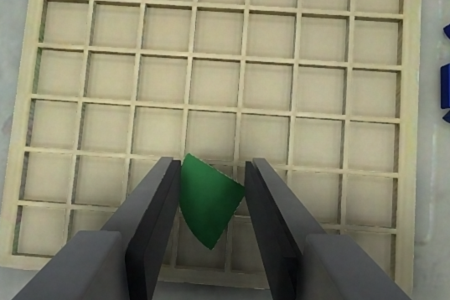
width of the dark green quarter circle seen at (x=210, y=214)?
A: 15.3 centimeters
B: 7.7 centimeters
C: 2.0 centimeters
D: 3.9 centimeters
Answer: C
From this vantage point, how far off is the dark green quarter circle seen at (x=210, y=214)?
A: 13.0 centimeters
B: 7.7 centimeters
C: 4.6 centimeters
D: 2.7 centimeters
Answer: B
